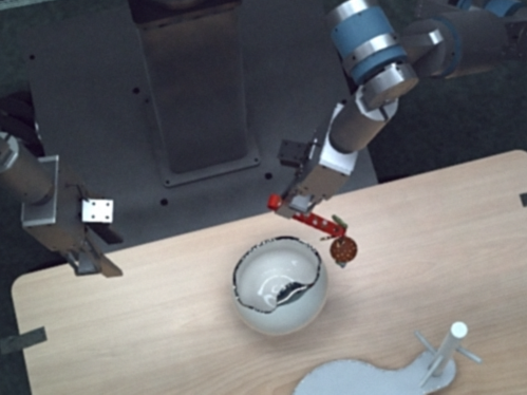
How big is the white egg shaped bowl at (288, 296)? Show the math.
Real span ≈ 14.1 cm
Edges: (244, 321), (315, 249)
Apparent span = √((315 - 244)² + (321 - 249)²) = 101 px
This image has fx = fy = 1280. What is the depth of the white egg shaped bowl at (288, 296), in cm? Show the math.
Depth = focal length · real span / apparent span = 1280 · 14.1 / 101 = 178.7 cm
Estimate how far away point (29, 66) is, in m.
2.310
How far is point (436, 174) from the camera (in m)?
1.908
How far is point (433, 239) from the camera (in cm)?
187.4
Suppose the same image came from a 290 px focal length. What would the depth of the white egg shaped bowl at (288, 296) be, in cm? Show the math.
Depth = focal length · real span / apparent span = 290 · 14.1 / 101 = 40.5 cm
